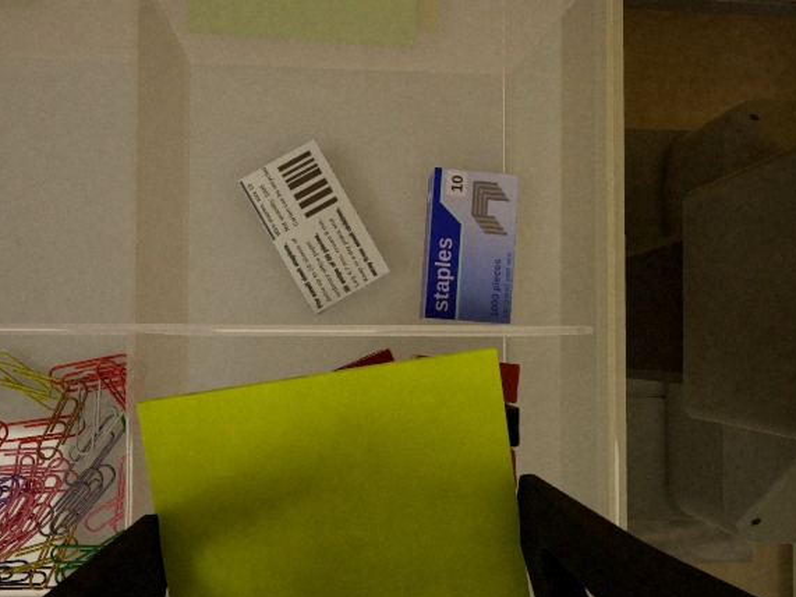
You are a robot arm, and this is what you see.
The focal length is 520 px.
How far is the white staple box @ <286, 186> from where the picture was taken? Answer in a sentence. Seen from the camera, the white staple box @ <286, 186> lies at a depth of 17.0cm.
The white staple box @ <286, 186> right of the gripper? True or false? False.
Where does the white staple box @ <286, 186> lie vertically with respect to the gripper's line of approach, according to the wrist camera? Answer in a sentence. The TCP, moving up or down in the tool frame to center on the white staple box @ <286, 186>, needs to go 5.4cm up.
